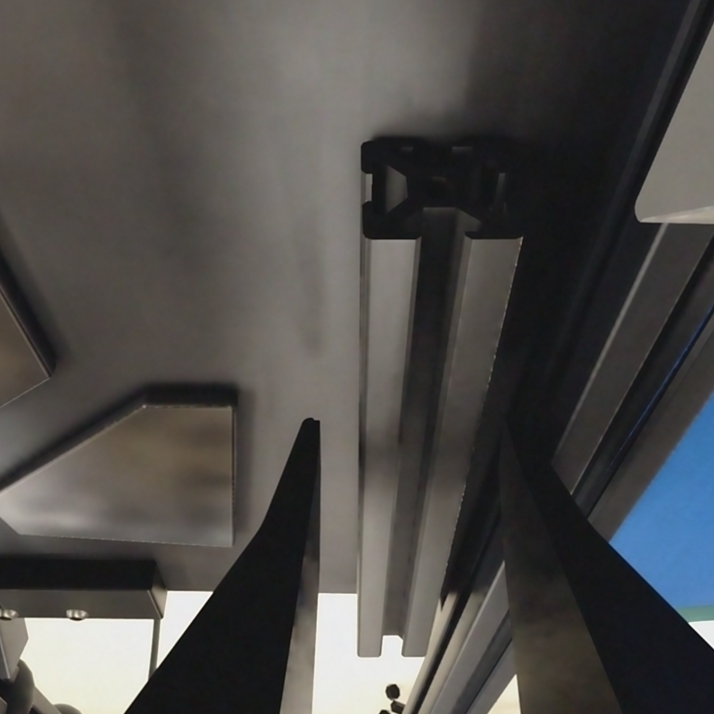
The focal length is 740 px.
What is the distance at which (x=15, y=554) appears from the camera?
0.681 feet

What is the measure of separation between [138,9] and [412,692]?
270 millimetres

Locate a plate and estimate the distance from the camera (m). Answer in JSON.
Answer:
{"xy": [112, 493], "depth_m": 0.171}

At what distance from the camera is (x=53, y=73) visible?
0.310ft

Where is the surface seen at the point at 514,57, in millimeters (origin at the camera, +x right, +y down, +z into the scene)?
(20, -38, 93)

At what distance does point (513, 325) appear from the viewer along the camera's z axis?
0.133 metres

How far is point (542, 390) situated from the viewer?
0.430 ft

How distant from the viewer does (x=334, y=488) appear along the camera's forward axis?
0.179 metres

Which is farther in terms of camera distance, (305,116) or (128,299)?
(128,299)

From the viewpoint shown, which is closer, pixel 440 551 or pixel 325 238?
pixel 325 238

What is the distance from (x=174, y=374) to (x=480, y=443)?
67mm

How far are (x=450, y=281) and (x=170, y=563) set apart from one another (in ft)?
0.478

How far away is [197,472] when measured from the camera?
164 millimetres

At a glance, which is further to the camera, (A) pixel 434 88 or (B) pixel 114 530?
(B) pixel 114 530

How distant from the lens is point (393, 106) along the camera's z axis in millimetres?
99

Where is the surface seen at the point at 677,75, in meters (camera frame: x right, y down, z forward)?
(0.036, -0.032, 0.084)

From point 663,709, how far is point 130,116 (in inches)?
3.85

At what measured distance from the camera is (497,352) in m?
0.139

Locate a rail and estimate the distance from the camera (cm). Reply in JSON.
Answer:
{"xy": [416, 223], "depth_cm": 9.4}
